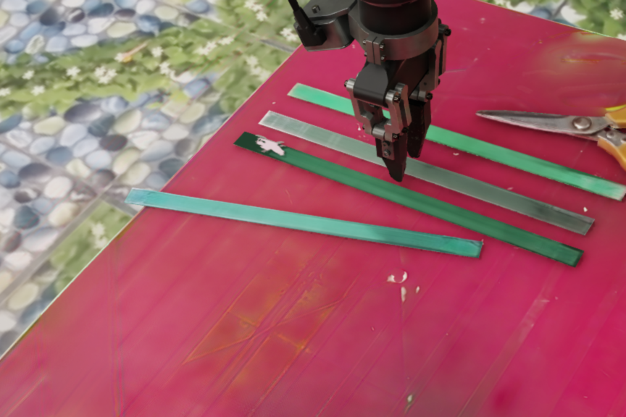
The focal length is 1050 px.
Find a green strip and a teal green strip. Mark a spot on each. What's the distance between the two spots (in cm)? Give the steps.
Green strip: at (548, 245), depth ≈ 77.2 cm
Teal green strip: at (312, 222), depth ≈ 82.3 cm
Gap in the image plane ≈ 17.2 cm
Depth gap = 82.3 − 77.2 = 5.1 cm
Straight-line distance = √(gap in the image plane² + depth gap²) = √(17.2² + 5.1²) = 17.9 cm
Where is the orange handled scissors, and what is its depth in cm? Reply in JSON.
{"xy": [593, 129], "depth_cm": 83.4}
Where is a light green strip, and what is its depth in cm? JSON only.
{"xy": [545, 167], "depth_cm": 82.3}
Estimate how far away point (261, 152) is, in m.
0.883
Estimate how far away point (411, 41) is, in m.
0.702
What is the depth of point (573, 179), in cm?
81.0
